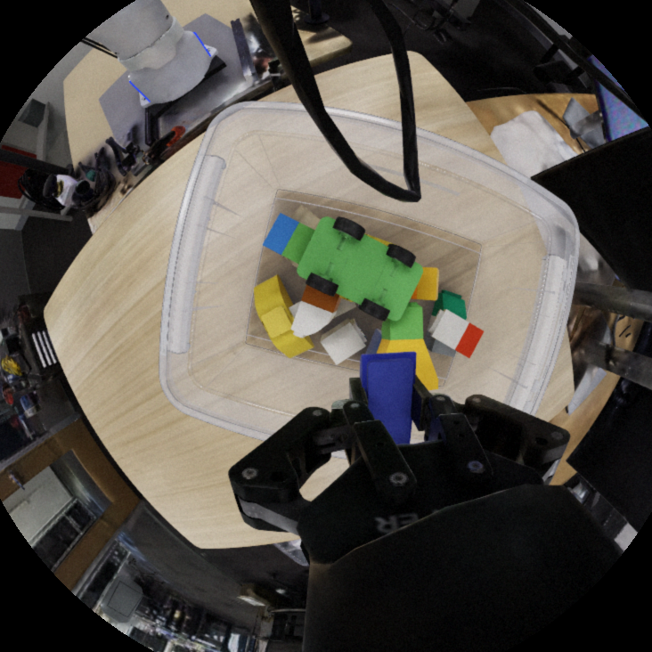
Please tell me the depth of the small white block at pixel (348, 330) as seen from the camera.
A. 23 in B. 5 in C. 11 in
C. 11 in
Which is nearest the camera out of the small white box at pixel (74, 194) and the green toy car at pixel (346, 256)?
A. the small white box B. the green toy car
B. the green toy car
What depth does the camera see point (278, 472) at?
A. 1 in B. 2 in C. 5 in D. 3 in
D. 3 in
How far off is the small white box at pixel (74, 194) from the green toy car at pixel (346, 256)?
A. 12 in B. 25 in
B. 25 in
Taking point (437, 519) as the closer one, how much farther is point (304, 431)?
3 in
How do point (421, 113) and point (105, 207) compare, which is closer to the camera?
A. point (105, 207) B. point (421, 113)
B. point (421, 113)
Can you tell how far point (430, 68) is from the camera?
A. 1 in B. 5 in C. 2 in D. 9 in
D. 9 in
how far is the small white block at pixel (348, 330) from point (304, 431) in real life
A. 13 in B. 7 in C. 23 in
B. 7 in
